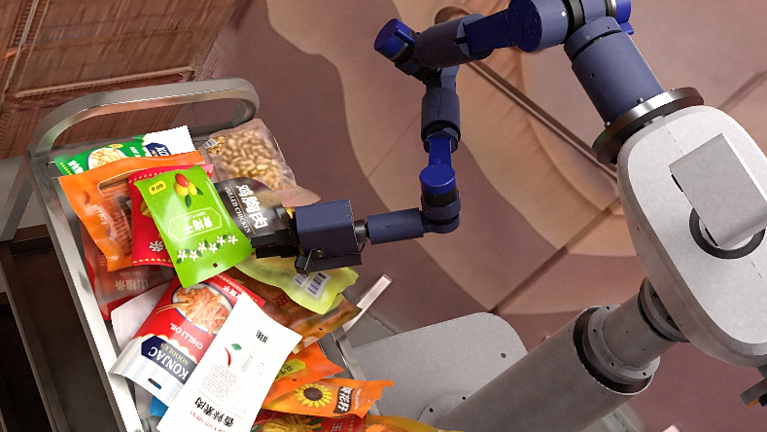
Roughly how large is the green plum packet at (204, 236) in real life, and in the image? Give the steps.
True size ≈ 17.8 cm
Edges: (173, 170), (221, 272)
Size in pixels = √((221 − 173)² + (272 − 170)²) = 113 px
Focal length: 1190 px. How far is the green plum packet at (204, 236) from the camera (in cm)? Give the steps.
Distance = focal length × true size / size in pixels = 1190 × 17.8 / 113 = 187.5 cm
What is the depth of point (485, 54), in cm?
186.3
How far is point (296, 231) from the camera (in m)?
1.797
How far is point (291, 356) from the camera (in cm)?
190.5
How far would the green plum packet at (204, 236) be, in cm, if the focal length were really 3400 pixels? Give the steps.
Distance = focal length × true size / size in pixels = 3400 × 17.8 / 113 = 535.6 cm
